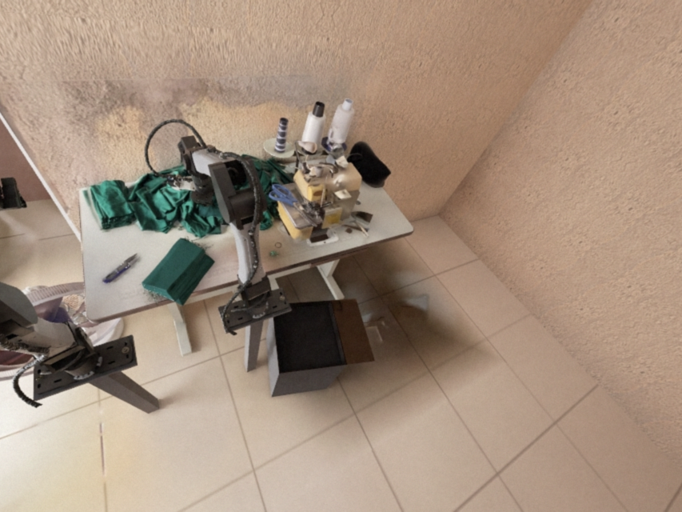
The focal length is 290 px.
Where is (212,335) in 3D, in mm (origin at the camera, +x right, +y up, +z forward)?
(-686, -418, 1458)

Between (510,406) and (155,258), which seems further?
(510,406)

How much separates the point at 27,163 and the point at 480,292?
2.98 m

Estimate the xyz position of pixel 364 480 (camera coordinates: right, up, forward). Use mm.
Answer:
(91, -978, 1276)

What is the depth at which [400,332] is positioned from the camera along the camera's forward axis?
70.72 inches

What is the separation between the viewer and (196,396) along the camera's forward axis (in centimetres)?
127.2

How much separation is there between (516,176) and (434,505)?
1.94m

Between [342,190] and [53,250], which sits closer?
[342,190]

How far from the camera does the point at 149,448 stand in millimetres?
1112

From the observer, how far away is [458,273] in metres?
2.26

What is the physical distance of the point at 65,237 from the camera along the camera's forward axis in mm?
1552

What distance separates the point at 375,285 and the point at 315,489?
3.752 ft

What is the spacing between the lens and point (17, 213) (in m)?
1.56

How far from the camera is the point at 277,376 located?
3.757ft

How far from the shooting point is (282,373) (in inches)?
43.07

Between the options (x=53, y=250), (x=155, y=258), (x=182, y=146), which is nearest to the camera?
(x=182, y=146)

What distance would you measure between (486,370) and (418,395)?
1.631 ft
